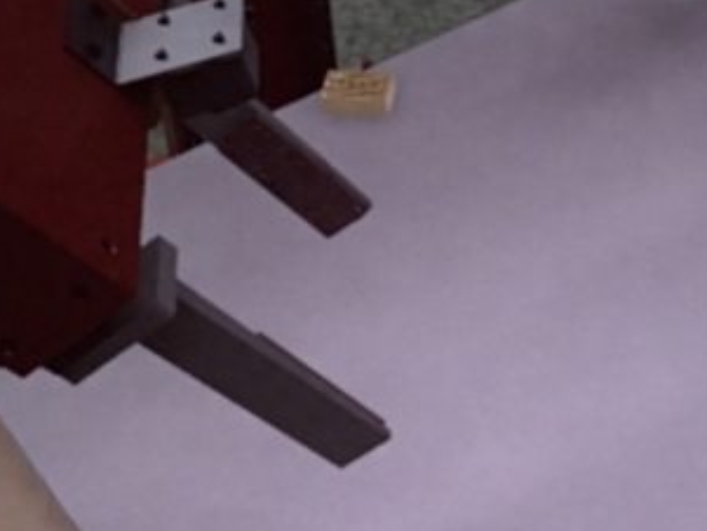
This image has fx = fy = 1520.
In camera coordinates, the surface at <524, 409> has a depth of 60.7 cm.
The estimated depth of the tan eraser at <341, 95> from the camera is 75.2 cm.
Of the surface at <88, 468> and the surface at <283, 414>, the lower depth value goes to the surface at <283, 414>.
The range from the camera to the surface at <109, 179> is 37.9 cm.
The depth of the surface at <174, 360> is 41.3 cm.
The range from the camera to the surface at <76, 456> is 60.9 cm.
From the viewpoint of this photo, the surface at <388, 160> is 72.9 cm away.
